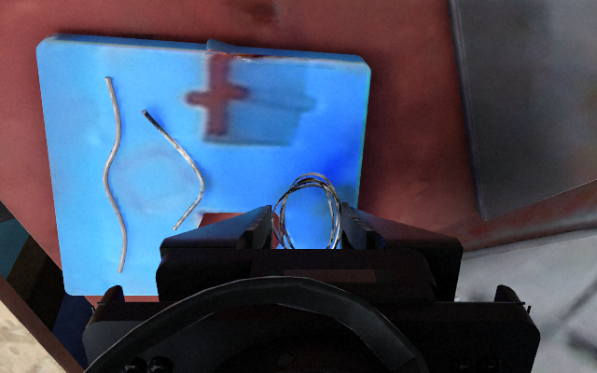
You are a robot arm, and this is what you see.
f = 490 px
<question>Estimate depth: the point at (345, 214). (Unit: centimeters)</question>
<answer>18.4 centimeters, roughly.</answer>
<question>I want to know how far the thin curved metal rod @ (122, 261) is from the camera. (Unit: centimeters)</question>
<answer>Looks like 24.2 centimeters.</answer>
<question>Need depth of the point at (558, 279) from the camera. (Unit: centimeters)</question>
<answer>I'd say 31.5 centimeters.</answer>
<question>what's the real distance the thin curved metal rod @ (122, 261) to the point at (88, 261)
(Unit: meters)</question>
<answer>Roughly 0.017 meters.</answer>
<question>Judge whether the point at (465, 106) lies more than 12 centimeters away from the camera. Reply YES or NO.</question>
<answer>YES</answer>
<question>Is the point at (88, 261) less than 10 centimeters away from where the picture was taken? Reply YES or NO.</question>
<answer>NO</answer>
